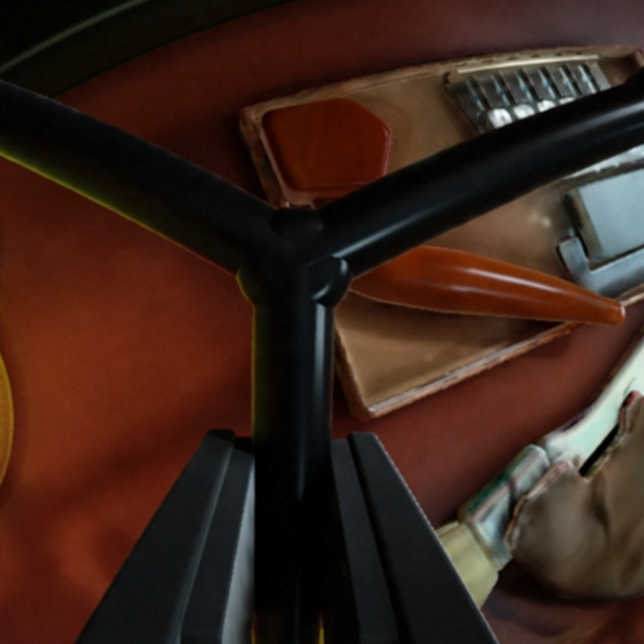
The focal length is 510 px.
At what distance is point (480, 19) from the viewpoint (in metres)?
0.161

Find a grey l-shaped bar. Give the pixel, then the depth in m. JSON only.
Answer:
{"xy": [627, 276], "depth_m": 0.158}

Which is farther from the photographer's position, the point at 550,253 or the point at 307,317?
the point at 550,253

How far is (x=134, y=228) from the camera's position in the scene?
137 mm

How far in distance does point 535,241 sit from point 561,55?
7.4cm

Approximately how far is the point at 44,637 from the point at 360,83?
0.197 metres

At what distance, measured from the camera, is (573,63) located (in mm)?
158

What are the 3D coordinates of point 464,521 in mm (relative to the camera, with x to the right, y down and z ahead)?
(43, 57, 139)

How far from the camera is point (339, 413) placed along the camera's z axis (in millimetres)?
143

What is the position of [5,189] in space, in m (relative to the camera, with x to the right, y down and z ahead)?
(-0.092, -0.045, 0.131)

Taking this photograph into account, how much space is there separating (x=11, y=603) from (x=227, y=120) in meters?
0.163

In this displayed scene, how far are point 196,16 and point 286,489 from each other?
0.453 feet

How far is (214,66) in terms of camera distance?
144mm

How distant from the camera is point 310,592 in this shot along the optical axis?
0.200ft

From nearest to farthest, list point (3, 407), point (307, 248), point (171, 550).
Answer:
point (171, 550)
point (307, 248)
point (3, 407)

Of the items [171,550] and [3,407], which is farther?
[3,407]

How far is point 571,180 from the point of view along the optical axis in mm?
158

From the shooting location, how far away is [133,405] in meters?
0.133
